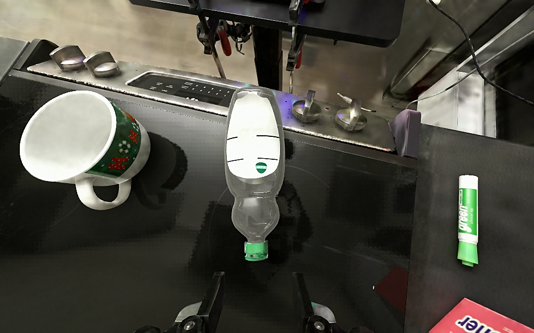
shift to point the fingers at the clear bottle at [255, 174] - Left: 1 cm, up: 7 cm
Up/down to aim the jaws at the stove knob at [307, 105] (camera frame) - Up
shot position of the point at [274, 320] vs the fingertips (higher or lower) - Lower
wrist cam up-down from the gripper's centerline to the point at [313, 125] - Up: 14 cm
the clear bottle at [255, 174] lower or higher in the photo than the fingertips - Higher
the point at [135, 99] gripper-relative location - Left: 24 cm, up: 20 cm, forward: 21 cm
